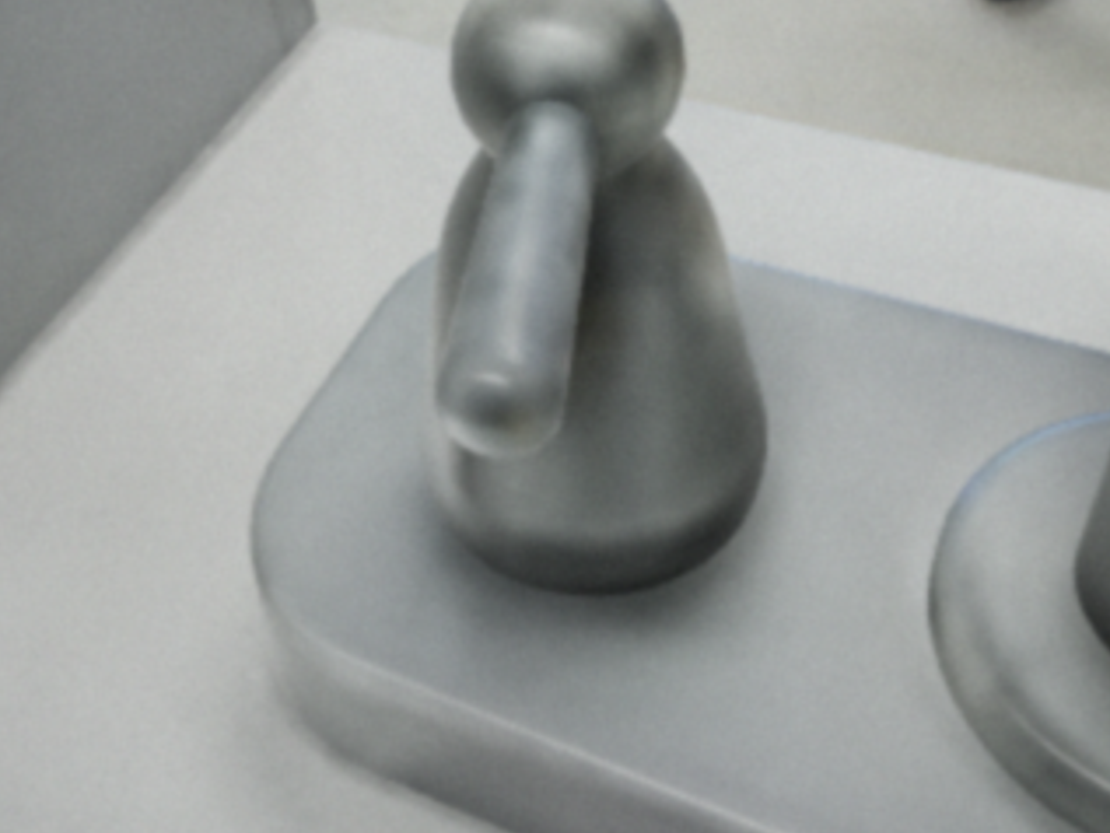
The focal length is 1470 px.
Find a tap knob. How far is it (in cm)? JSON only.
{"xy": [562, 292], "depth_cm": 8.6}
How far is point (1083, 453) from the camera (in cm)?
12.1
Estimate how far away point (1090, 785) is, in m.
0.102
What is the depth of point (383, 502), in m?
0.132
